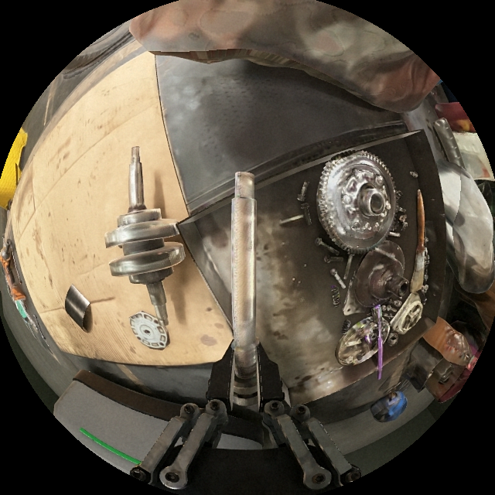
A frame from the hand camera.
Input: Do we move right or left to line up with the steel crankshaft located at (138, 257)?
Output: Left, I think.
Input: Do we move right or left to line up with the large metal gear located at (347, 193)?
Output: Right, I think.
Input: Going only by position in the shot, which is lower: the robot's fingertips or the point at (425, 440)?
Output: In the shot, the point at (425, 440) appears lower than the robot's fingertips.
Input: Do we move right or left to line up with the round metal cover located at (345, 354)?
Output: Right, I think.
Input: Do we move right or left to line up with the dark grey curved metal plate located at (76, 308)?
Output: Left, I think.
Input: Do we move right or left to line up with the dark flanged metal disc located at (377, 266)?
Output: Right, I think.
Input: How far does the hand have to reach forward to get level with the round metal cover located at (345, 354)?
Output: About 3.6 in along the axis.
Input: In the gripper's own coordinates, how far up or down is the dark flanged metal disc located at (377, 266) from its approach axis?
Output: The TCP, moving up or down in the gripper's frame to center on the dark flanged metal disc located at (377, 266), needs to go 1.3 in up.
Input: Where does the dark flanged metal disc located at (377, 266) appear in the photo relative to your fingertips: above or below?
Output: In the photo, the dark flanged metal disc located at (377, 266) is above the fingertips.
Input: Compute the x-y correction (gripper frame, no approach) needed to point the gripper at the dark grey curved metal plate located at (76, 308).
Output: Move the gripper 13.7 in left and 2.7 in down.
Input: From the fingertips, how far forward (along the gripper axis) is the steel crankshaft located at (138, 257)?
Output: Approximately 0.8 in.
